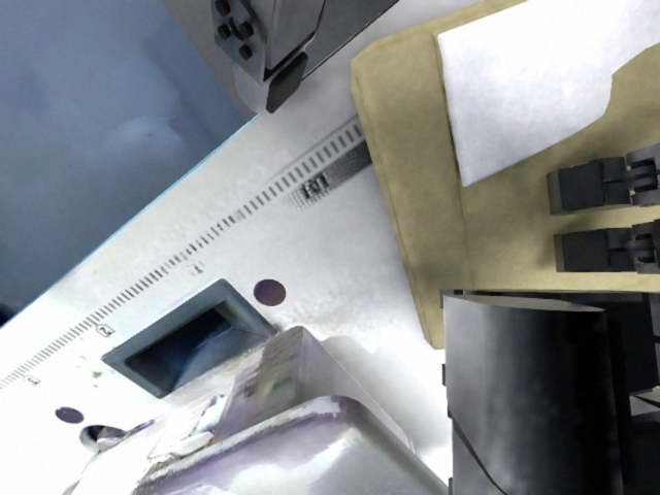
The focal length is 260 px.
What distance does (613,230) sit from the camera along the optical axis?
0.444 ft

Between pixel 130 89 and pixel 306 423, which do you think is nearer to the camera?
pixel 306 423

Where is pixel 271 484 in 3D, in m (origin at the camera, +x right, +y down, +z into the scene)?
(-0.025, 0.101, 0.113)

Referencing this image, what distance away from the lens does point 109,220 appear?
0.919 m

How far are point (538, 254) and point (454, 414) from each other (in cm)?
16.3

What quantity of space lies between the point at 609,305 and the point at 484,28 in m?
0.124

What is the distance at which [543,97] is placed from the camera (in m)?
0.128

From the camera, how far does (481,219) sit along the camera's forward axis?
0.158 m

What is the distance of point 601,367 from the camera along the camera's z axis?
30 millimetres

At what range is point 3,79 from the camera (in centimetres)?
73.9

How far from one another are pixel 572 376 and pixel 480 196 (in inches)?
5.64

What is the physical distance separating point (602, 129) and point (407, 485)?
0.645ft

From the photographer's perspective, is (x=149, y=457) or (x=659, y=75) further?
(x=149, y=457)

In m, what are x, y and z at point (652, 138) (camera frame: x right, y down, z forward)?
(0.170, -0.057, 0.140)

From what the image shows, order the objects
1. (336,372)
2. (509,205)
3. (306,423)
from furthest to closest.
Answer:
1. (336,372)
2. (509,205)
3. (306,423)

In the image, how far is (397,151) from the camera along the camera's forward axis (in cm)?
13.9

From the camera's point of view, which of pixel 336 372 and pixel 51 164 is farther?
pixel 51 164

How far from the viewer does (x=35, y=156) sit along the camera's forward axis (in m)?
0.826

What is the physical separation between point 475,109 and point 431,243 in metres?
0.073

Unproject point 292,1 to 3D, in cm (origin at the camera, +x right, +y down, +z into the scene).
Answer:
(-1.0, -6.8, 7.3)

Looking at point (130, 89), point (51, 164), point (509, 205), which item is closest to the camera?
point (509, 205)

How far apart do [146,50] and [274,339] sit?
913mm

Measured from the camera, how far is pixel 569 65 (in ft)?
0.403
